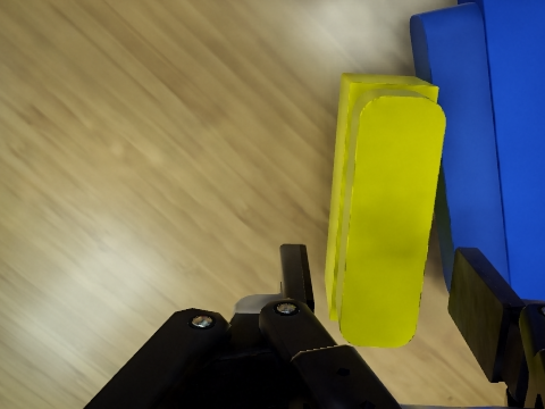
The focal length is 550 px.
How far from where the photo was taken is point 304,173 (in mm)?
242

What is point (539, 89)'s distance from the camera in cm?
19.6

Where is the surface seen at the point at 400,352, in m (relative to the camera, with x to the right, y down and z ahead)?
(0.063, 0.073, 0.269)

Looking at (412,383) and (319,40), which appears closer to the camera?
(319,40)

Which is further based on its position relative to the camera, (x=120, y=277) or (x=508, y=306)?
(x=120, y=277)

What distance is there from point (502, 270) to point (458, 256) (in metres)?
0.071

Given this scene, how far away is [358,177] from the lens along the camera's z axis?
18.1cm

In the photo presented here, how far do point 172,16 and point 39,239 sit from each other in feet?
0.393

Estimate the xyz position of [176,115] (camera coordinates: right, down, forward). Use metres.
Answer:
(-0.041, -0.038, 0.236)

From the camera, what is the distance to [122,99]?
0.235 meters

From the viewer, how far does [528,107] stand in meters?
0.198

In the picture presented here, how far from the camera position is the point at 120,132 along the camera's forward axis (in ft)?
0.786

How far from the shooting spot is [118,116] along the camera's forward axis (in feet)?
0.779

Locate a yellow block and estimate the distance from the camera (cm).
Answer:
(371, 261), 19.0 cm

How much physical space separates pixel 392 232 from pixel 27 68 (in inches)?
6.51

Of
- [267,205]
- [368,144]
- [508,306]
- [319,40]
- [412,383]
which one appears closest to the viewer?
[508,306]

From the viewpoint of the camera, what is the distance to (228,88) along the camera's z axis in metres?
0.232

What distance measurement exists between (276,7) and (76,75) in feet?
0.291
